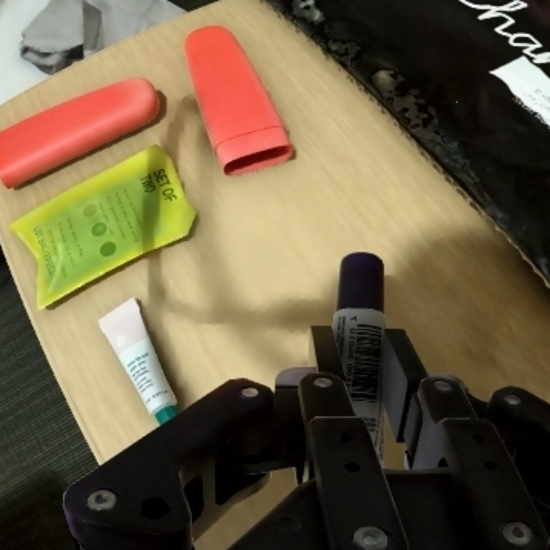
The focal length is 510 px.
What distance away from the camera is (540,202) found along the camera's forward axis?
0.258 m

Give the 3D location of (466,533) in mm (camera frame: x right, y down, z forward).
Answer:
(34, 45, 77)

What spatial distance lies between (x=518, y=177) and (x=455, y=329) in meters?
0.096

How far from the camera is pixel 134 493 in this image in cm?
8.2

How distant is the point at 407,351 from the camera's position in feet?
0.491

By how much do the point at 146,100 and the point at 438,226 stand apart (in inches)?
7.28

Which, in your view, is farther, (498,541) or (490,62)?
(490,62)

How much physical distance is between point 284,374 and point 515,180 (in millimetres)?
201

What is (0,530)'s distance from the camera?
0.869 metres

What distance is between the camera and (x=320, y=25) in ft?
1.034

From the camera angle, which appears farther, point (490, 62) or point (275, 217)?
point (490, 62)

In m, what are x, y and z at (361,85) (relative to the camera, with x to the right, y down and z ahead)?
(0.053, -0.120, 0.302)

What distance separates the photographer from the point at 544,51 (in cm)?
31.4

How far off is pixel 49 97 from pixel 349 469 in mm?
324

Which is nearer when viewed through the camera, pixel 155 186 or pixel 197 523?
pixel 197 523

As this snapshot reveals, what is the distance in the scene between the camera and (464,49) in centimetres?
30.8

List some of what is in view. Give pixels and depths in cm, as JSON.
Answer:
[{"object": "yellow packet", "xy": [100, 206], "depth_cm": 26.9}, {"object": "white tube", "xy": [134, 355], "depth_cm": 23.8}]

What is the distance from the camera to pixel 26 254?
27.0 cm
